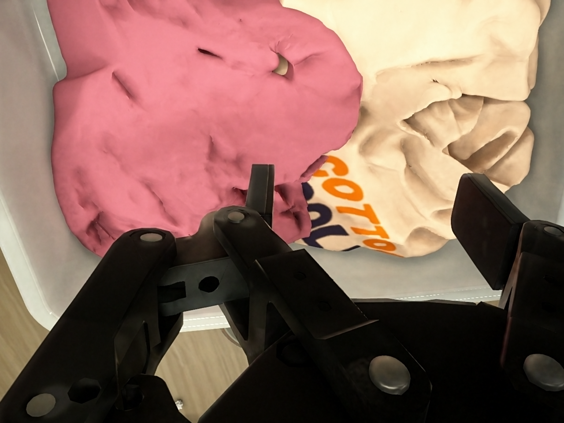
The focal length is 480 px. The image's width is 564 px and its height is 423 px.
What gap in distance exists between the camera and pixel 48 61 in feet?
1.079

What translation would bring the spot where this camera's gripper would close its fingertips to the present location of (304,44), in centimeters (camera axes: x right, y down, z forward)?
(-1.4, -9.3, 12.3)

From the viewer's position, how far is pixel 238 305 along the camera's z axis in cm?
12.2

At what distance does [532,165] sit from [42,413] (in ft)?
1.079

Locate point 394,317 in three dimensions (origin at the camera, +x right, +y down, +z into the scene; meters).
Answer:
(0.022, 0.021, 0.095)

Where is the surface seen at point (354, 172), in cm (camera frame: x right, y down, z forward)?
(4.7, -2.5, 31.3)

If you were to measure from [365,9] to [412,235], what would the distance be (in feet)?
0.508

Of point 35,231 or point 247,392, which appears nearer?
point 247,392

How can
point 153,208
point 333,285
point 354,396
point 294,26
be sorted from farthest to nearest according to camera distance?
point 153,208 → point 294,26 → point 333,285 → point 354,396

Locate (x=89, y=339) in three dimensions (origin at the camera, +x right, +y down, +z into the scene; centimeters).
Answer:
(-3.4, 2.3, 8.5)

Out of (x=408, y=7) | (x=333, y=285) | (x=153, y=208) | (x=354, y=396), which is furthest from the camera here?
(x=153, y=208)

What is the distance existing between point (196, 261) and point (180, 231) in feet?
0.760

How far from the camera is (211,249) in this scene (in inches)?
4.69

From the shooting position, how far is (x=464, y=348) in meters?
0.089

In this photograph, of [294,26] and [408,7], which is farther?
[294,26]

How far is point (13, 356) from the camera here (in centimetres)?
46.0

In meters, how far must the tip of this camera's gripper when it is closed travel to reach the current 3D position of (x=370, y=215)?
0.162

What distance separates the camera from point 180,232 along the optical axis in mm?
342

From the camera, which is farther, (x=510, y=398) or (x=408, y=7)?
(x=408, y=7)

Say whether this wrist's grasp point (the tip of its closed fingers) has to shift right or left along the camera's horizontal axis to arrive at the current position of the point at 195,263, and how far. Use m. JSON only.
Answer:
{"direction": "left", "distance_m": 0.048}

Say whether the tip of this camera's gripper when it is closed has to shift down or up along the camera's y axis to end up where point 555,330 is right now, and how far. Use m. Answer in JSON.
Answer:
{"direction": "down", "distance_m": 0.029}

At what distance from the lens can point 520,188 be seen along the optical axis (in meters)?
0.340

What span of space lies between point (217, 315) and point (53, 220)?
0.420 feet

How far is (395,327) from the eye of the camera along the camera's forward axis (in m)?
0.093

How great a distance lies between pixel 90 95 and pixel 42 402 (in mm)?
271

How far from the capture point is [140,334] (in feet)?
0.330

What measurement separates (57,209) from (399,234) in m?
0.237
